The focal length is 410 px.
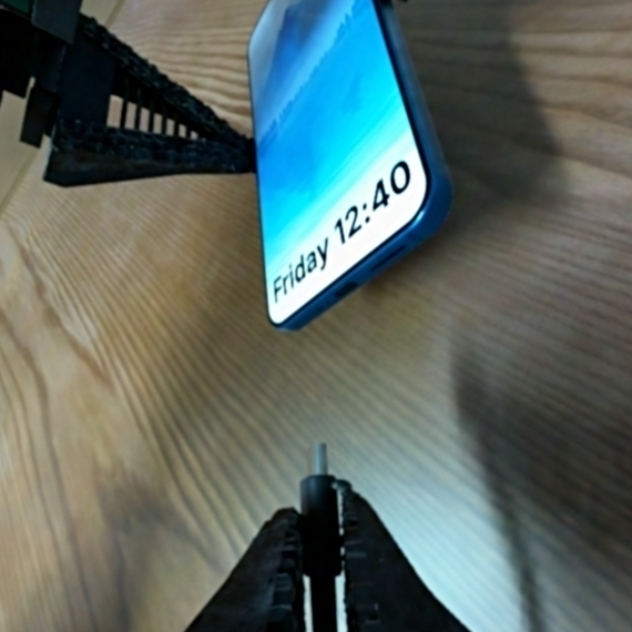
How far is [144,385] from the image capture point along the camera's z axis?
0.240m

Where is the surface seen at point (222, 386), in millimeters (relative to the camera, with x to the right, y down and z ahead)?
(-46, 35, 203)

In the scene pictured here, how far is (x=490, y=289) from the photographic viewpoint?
0.142m

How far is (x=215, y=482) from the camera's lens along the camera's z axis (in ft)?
0.608

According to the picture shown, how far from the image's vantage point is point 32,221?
460 mm

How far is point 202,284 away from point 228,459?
103mm

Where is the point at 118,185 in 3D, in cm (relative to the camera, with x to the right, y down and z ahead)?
(-17.0, -11.1, 35.6)

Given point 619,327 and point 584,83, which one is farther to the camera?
point 584,83

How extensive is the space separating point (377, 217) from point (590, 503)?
94mm

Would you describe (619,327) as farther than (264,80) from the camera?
No

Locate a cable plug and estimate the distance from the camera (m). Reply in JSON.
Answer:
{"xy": [325, 554], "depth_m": 0.081}

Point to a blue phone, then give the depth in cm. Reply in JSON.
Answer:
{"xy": [338, 120], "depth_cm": 12.5}

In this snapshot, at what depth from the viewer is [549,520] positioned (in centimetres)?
11.2

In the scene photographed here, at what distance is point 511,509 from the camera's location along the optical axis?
4.64 inches

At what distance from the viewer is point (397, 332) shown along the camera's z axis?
0.517ft

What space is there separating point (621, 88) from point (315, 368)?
148 millimetres

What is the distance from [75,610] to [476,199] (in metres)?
0.275

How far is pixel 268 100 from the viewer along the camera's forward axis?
171mm

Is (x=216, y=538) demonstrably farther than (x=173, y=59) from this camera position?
No
